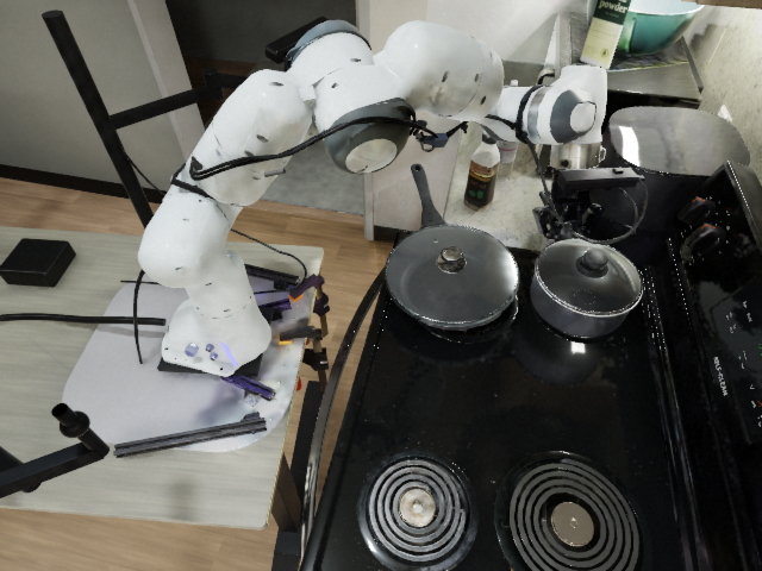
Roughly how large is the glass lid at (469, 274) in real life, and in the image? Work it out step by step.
Physical size: about 26.4 cm
Edge pixels: (384, 274), (517, 274)
Apparent size = 517 - 384 = 133 px
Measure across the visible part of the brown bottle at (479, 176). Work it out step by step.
Physical size: about 7.2 cm
Edge pixels: (467, 174), (496, 179)
Apparent size = sqrt((496 - 467)^2 + (179 - 174)^2) = 29 px
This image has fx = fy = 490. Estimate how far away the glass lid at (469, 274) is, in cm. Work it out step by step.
Distance from the camera = focal length * physical size / apparent size = 490 * 26.4 / 133 = 97.3 cm
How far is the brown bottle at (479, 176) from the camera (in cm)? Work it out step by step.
Distance from the camera = focal length * physical size / apparent size = 490 * 7.2 / 29 = 121.7 cm
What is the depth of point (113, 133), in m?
1.050
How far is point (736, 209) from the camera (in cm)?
81.3
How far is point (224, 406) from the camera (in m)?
0.974
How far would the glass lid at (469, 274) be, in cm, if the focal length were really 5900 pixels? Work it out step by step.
Distance from the camera = focal length * physical size / apparent size = 5900 * 26.4 / 133 = 1171.1 cm
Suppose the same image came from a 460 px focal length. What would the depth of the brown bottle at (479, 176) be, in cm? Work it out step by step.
Distance from the camera = focal length * physical size / apparent size = 460 * 7.2 / 29 = 114.2 cm
